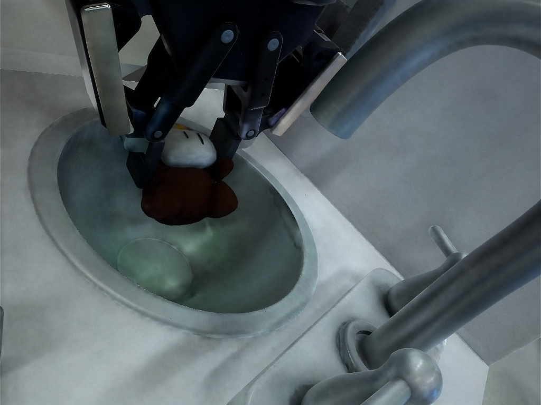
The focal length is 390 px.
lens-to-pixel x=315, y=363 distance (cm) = 15.7
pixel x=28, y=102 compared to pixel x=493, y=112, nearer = pixel x=28, y=102
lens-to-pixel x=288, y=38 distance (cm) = 18.8
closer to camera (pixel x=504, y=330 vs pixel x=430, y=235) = pixel x=430, y=235
